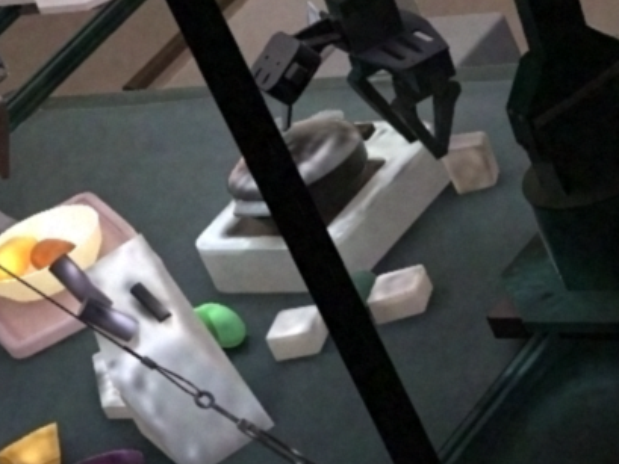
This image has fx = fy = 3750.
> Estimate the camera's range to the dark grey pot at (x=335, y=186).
Approximately 3.00 m.
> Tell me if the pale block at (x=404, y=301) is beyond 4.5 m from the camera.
No.
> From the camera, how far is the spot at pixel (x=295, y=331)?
Approximately 2.92 m.
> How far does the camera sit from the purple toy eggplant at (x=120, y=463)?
Approximately 2.85 m.
